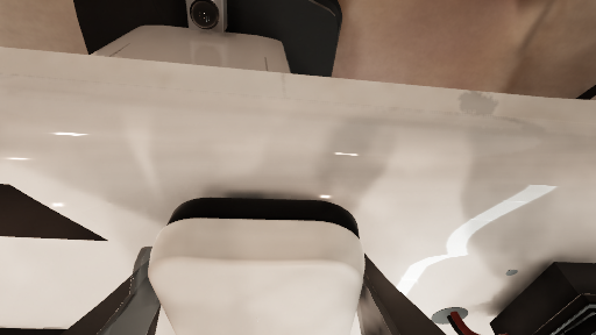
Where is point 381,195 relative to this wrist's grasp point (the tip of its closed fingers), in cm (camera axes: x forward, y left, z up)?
(0.5, -4.1, 2.4)

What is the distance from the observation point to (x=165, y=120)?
10.0 centimetres

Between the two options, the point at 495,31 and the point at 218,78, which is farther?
the point at 495,31

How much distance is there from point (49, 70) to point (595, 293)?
0.21m

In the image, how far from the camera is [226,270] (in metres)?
0.08

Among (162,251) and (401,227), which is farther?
(401,227)

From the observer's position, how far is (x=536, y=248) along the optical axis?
0.13 metres

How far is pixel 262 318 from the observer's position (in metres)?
0.09

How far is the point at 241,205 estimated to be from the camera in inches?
3.69

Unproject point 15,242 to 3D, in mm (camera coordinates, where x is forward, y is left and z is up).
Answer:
(118, 106, -28)

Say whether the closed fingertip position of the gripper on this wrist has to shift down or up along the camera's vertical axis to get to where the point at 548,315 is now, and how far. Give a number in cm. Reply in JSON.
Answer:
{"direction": "down", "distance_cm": 2.8}

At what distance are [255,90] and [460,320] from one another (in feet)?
0.50

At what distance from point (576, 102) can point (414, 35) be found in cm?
73.0

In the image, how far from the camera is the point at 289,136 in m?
0.10

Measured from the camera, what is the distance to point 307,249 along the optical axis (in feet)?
0.27

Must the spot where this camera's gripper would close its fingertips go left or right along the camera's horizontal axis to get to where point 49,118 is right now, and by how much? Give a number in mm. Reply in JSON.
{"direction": "left", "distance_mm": 65}

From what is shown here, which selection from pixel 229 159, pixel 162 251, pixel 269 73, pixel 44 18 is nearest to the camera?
pixel 162 251

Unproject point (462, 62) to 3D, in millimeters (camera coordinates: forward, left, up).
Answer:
(823, -434, 277)

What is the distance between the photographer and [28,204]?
4.19 inches

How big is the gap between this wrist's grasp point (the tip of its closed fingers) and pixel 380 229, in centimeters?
4.7

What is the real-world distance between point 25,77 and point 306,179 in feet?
0.32

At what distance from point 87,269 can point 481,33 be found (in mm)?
925

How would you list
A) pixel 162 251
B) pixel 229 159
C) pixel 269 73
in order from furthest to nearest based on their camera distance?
1. pixel 269 73
2. pixel 229 159
3. pixel 162 251

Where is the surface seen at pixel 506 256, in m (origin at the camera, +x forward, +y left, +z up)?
(0.133, -0.089, -0.038)

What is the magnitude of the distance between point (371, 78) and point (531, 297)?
30.41 inches

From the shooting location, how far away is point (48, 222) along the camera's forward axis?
4.40 inches

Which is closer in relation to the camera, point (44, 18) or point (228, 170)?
point (228, 170)
